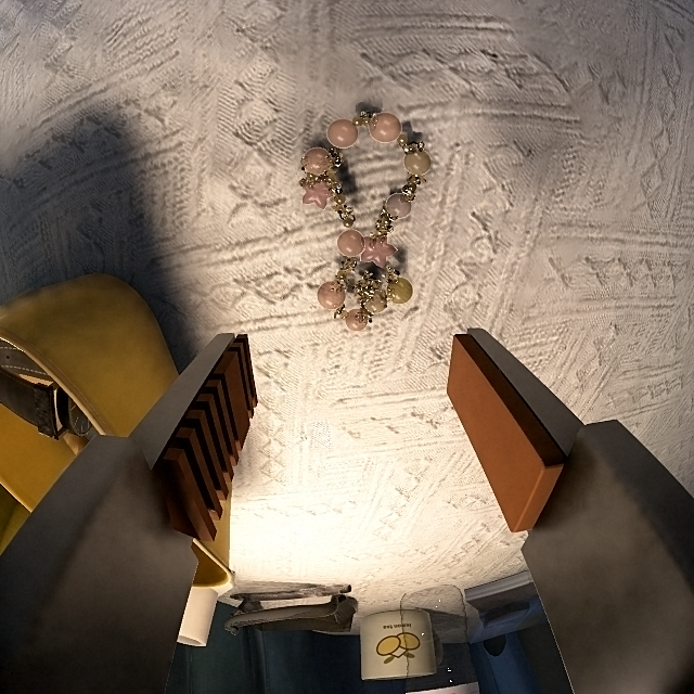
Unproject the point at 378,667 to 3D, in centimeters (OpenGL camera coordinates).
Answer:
(3.5, -34.9, -26.6)

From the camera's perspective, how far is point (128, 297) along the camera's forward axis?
0.342ft

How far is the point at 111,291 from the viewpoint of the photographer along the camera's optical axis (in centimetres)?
9.9

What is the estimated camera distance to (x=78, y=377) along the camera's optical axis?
0.231ft

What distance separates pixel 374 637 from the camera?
30.0cm

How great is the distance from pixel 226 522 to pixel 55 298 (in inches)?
4.74

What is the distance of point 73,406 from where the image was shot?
9.2cm

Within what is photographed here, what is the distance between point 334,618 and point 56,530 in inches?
15.78

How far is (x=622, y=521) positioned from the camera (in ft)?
0.073

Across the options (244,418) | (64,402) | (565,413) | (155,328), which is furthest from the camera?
(155,328)

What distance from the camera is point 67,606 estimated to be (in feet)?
0.050

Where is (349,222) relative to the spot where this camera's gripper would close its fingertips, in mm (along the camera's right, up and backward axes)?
(0, 39, -23)

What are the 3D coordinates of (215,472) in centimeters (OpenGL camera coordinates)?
(-1.9, -1.8, -4.5)

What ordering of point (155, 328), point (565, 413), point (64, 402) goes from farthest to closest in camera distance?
point (155, 328)
point (64, 402)
point (565, 413)

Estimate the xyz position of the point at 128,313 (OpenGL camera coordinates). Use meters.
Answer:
(-0.073, 0.011, -0.101)

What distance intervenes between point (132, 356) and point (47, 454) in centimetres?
11.8

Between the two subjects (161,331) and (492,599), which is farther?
(492,599)

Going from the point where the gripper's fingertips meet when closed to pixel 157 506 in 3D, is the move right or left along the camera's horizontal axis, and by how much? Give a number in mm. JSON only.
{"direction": "left", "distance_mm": 23}

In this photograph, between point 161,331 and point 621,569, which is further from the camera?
point 161,331

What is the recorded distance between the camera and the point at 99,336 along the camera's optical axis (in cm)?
8.3

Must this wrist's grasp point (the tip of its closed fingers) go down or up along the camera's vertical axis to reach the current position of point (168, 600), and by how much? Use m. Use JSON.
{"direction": "down", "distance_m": 0.026}

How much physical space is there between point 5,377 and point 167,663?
0.118 meters

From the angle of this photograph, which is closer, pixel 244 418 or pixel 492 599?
pixel 244 418

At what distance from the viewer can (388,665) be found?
0.867 feet

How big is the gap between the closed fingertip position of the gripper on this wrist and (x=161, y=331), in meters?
0.086

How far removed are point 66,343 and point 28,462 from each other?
0.402 feet

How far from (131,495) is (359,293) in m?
0.088
